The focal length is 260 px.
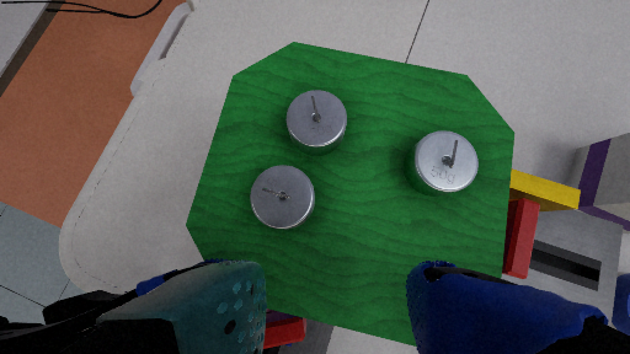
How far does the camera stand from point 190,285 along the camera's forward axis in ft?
0.149

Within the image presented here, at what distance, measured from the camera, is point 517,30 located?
0.944 feet

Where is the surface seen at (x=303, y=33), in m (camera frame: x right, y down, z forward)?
(-0.013, -0.161, 0.292)

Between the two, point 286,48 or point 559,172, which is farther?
point 559,172

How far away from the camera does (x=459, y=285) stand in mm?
47

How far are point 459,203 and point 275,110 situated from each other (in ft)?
0.299

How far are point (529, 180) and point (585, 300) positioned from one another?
0.104 meters

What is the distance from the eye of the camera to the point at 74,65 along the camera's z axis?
0.541 m

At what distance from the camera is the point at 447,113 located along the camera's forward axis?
4.67 inches

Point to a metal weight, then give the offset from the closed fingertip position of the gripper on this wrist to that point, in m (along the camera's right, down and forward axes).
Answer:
(425, 170), offset (0.036, -0.032, 0.028)

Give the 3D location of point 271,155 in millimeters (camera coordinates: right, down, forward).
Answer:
(-20, -10, 116)

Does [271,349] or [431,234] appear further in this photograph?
[271,349]

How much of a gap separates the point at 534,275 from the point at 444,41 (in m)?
0.243

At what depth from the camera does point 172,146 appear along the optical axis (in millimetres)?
269

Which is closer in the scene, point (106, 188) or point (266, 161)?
point (266, 161)

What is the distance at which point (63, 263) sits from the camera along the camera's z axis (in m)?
0.249

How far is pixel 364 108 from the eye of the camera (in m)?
0.120

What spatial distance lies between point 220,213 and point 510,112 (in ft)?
0.987
